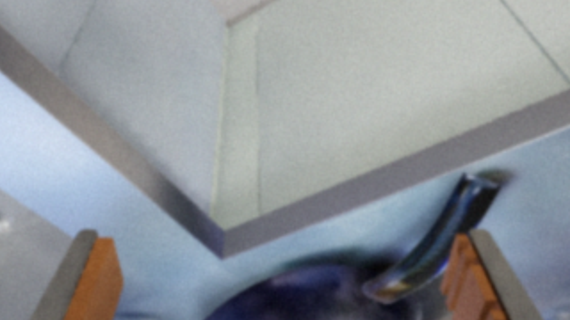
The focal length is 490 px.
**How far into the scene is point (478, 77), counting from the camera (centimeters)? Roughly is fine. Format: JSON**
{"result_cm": 60}

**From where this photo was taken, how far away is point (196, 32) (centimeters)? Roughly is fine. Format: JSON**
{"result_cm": 91}

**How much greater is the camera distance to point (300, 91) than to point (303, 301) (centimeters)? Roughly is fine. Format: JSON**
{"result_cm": 20}

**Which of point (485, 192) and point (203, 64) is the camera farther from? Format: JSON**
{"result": "point (203, 64)"}

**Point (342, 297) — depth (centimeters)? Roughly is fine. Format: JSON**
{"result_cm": 59}

